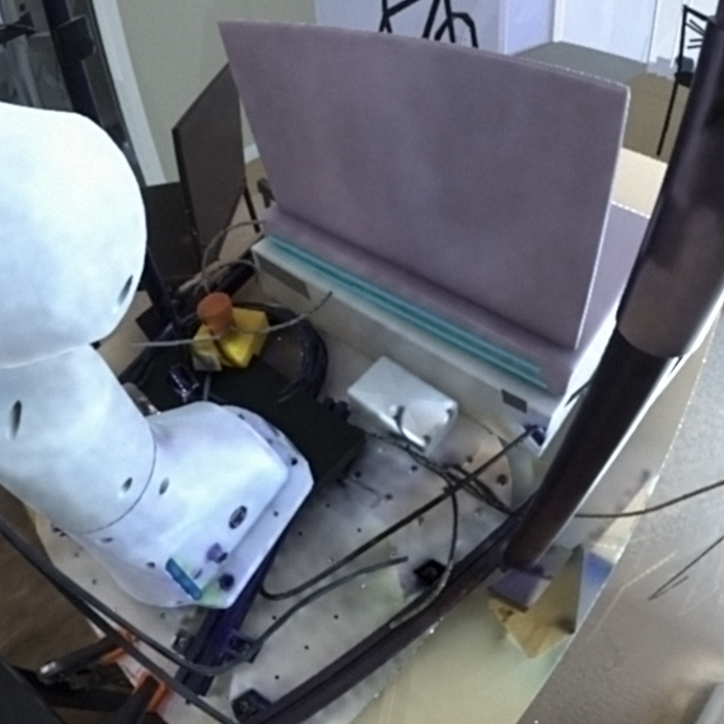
- Does the open hinged box at pixel (498, 222) lie beyond 600 mm of the camera?
a) No b) Yes
- a
- How far does the camera sit from the point at (419, 638)?
a) 563 mm b) 395 mm c) 276 mm d) 193 mm
- b
- checking depth order, the point at (701, 682) or the point at (42, 510) nearer the camera?
a) the point at (701, 682) b) the point at (42, 510)
- b
- How far does the point at (131, 242) sit from the open hinged box at pixel (498, 222)?
a) 579 mm b) 276 mm
- b
- Between the point at (690, 266) and the point at (94, 154), which is at greater depth?
a) the point at (94, 154) b) the point at (690, 266)
- a
